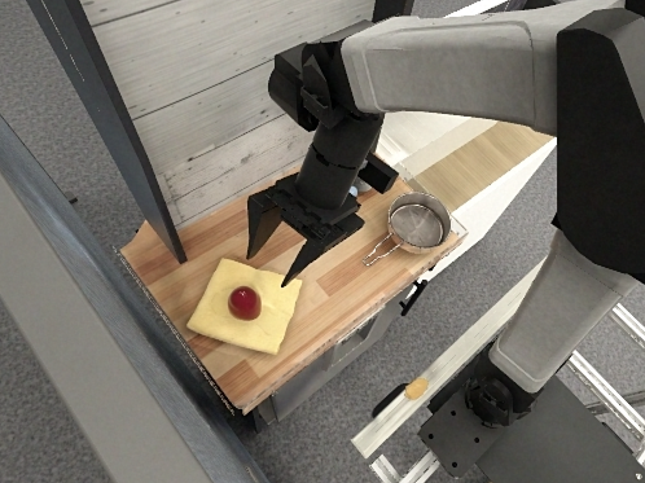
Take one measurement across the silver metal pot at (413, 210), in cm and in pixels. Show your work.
True size ≈ 7.9 cm
Opposite edges: (387, 224), (435, 248)
Apparent size = √((435 - 387)² + (248 - 224)²) = 54 px
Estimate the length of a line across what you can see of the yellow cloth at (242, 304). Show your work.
True size ≈ 11.6 cm
Opposite edges: (203, 293), (291, 319)
Apparent size = √((291 - 203)² + (319 - 293)²) = 92 px
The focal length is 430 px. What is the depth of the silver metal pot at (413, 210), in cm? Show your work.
Distance from the camera = focal length · true size / apparent size = 430 · 7.9 / 54 = 62.9 cm
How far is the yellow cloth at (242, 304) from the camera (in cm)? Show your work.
Distance from the camera = focal length · true size / apparent size = 430 · 11.6 / 92 = 54.2 cm
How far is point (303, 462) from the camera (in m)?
1.037
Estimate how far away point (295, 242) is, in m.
0.620
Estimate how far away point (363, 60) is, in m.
0.311
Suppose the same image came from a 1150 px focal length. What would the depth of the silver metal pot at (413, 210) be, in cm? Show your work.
Distance from the camera = focal length · true size / apparent size = 1150 · 7.9 / 54 = 168.2 cm
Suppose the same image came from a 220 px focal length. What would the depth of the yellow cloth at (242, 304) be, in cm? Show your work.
Distance from the camera = focal length · true size / apparent size = 220 · 11.6 / 92 = 27.7 cm
